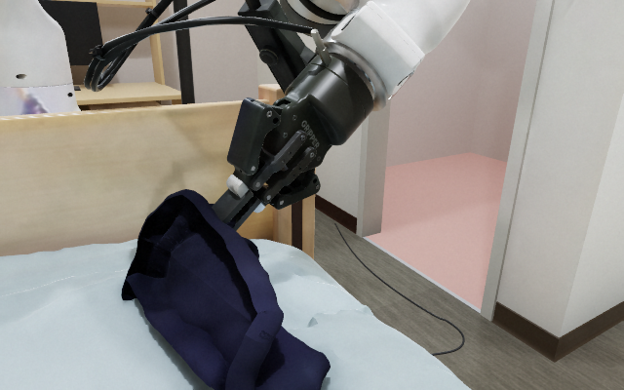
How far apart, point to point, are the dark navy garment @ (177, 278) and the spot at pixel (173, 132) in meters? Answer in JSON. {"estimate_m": 0.21}
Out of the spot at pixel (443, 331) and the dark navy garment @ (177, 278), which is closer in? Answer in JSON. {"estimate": "dark navy garment @ (177, 278)"}
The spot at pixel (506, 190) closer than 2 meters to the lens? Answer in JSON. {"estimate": true}
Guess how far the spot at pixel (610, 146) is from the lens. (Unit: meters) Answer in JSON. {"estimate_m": 1.20}
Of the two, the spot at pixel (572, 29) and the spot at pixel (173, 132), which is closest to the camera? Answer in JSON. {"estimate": "spot at pixel (173, 132)"}
